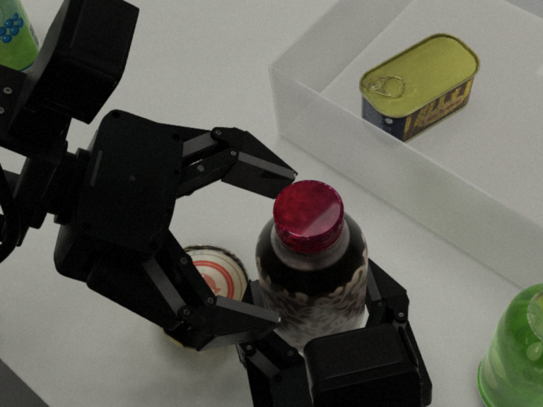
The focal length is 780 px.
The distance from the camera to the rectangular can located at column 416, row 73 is 659mm.
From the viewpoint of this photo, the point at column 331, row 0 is 788mm away.
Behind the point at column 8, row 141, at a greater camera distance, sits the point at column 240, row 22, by 428mm.
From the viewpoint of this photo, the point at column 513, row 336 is 470mm away.
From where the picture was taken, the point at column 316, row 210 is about 412mm away.
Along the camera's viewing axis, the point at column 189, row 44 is 769mm out.
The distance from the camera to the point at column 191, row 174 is 437mm.
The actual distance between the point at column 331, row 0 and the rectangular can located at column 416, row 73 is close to 172mm.
